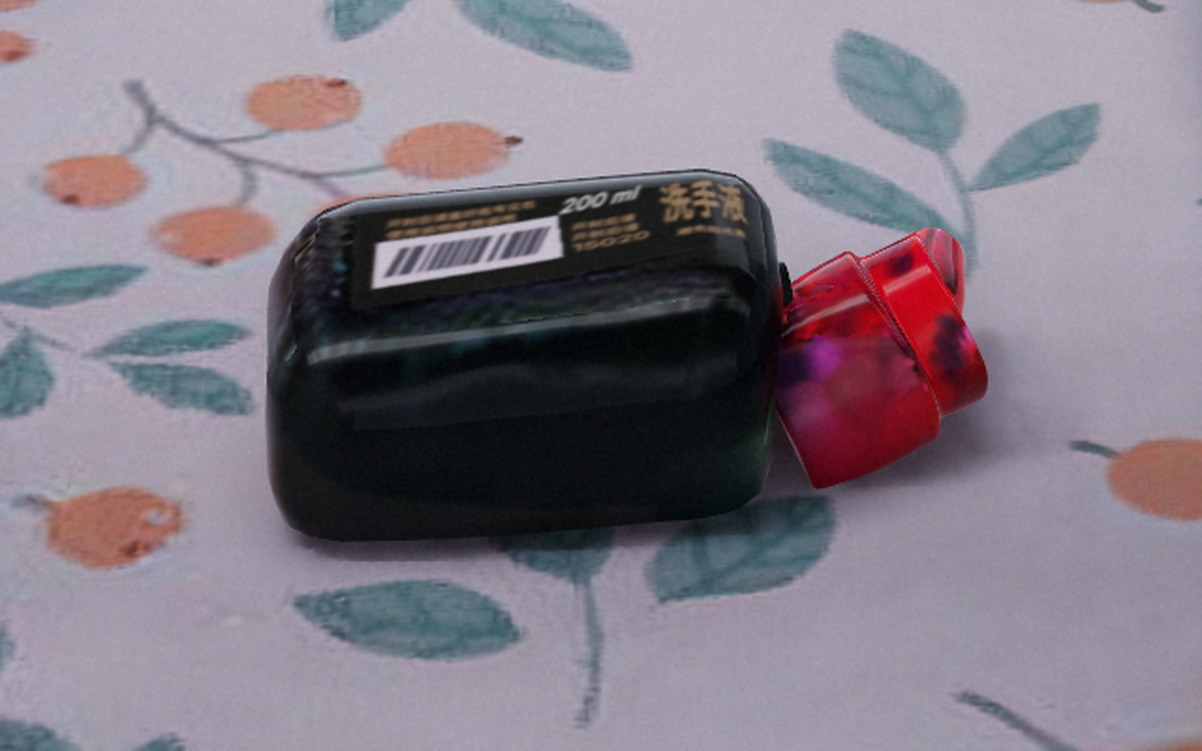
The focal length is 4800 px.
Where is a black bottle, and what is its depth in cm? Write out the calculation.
Pixel: (449, 412)
Edge pixels: (266, 380), (780, 336)
Size in pixels = sqrt((780 - 266)^2 + (380 - 336)^2) = 516 px
Physical size: about 7.7 cm
Depth = focal length * physical size / size in pixels = 4800 * 7.7 / 516 = 71.6 cm
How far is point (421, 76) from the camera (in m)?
0.858
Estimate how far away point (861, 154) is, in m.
0.827
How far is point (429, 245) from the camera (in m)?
0.732
